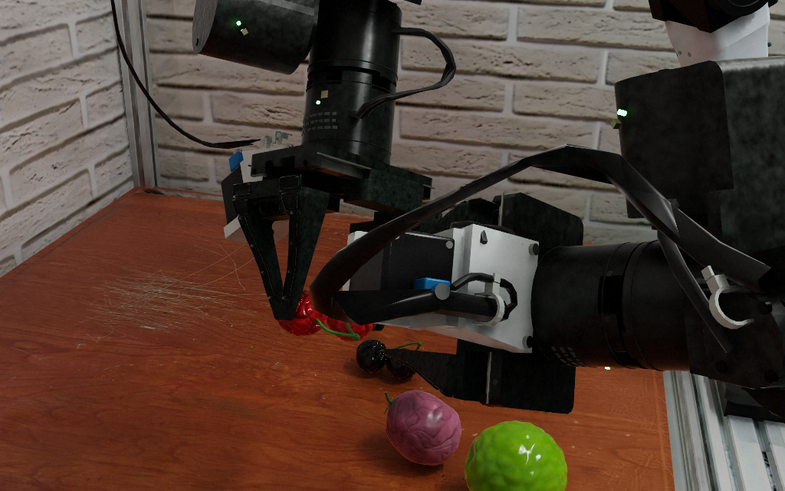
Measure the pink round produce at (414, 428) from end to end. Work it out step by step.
Actual size ~ 5.8 cm
Edges: (385, 428), (461, 428)
Size in the image = 461 - 385 = 76 px
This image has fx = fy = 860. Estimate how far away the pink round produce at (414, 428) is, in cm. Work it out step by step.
Distance from the camera = focal length * actual size / size in the image = 860 * 5.8 / 76 = 65.6 cm
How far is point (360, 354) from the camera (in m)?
0.782
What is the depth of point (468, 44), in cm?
107.1
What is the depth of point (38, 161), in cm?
100.8
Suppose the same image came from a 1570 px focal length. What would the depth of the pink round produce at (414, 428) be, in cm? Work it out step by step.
Distance from the camera = focal length * actual size / size in the image = 1570 * 5.8 / 76 = 119.8 cm
